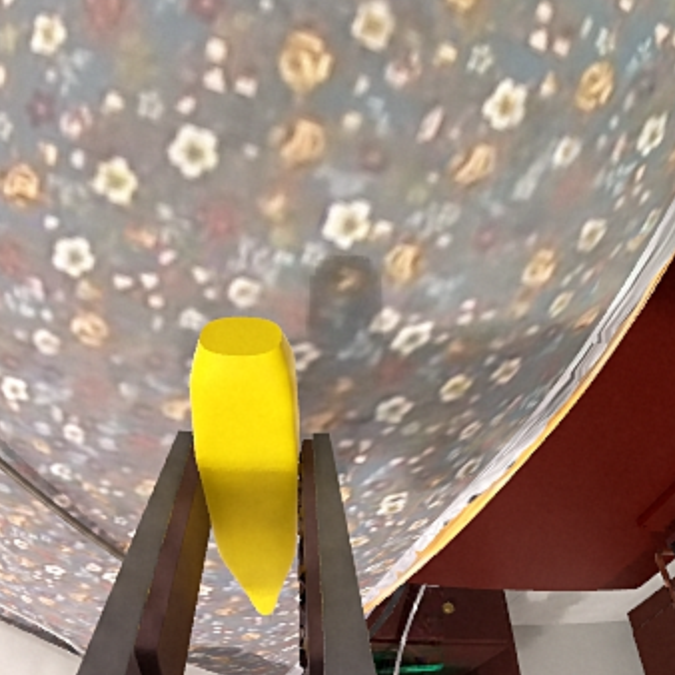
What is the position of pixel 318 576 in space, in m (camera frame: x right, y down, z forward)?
(-0.002, 0.035, 0.077)

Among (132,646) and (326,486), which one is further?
(326,486)

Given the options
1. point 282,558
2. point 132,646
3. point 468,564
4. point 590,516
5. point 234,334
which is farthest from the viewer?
point 468,564

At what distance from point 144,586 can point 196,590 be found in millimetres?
23

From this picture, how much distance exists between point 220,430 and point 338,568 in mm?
30

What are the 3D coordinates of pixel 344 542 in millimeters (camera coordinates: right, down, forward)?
(1, 32, 84)

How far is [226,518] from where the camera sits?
0.352 ft

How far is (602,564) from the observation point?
0.776 metres

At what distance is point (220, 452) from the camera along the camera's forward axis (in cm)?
9.4

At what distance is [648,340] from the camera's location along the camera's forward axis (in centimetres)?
49.7

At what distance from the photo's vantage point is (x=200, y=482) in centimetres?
10.0

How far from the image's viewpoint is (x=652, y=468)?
62.8 cm

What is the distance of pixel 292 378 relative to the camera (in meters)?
0.090

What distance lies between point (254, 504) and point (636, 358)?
1.683ft

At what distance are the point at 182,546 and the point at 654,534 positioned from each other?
0.875 m

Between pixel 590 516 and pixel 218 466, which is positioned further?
pixel 590 516

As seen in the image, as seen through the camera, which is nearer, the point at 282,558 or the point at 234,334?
the point at 234,334

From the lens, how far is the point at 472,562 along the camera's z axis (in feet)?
2.388

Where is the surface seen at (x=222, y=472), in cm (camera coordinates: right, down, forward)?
(-2.0, 2.5, 9.8)

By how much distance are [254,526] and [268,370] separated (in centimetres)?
4.2

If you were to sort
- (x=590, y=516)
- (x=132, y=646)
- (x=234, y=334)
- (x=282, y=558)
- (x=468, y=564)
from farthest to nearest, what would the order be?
(x=468, y=564), (x=590, y=516), (x=282, y=558), (x=234, y=334), (x=132, y=646)

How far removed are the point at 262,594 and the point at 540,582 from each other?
0.802 meters

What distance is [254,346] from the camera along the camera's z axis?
0.086 metres
